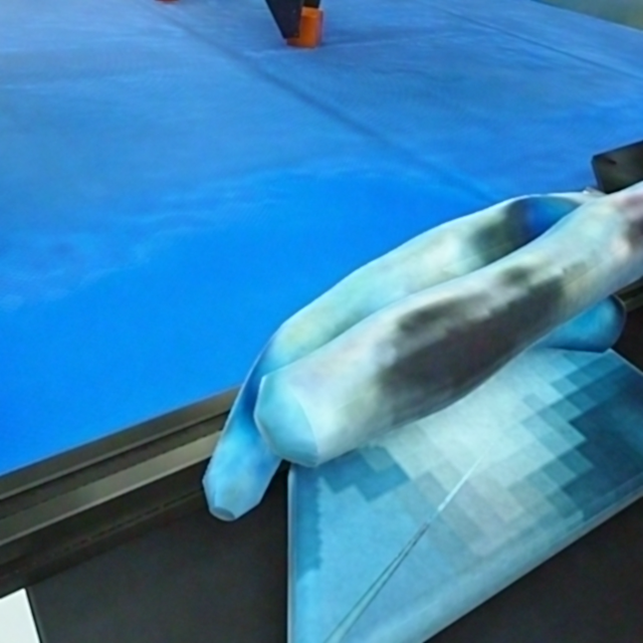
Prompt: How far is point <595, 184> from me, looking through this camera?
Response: Roughly 33.4 centimetres from the viewpoint.

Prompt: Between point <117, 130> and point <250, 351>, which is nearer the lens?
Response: That would be point <250, 351>.

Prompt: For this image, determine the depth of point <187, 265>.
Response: It's about 24.8 centimetres away.

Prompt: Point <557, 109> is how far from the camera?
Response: The camera is 42.6 centimetres from point <557, 109>.

